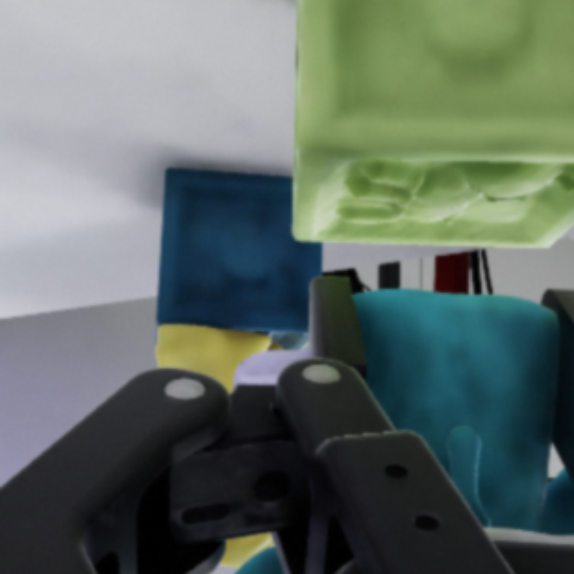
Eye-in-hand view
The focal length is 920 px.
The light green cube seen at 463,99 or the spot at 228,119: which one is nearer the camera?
the light green cube seen at 463,99
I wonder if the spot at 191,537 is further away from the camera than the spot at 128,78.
no
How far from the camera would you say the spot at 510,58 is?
approx. 0.152 meters
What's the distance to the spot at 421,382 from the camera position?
approx. 0.150 meters
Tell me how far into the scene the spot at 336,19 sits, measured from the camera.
approx. 0.152 meters
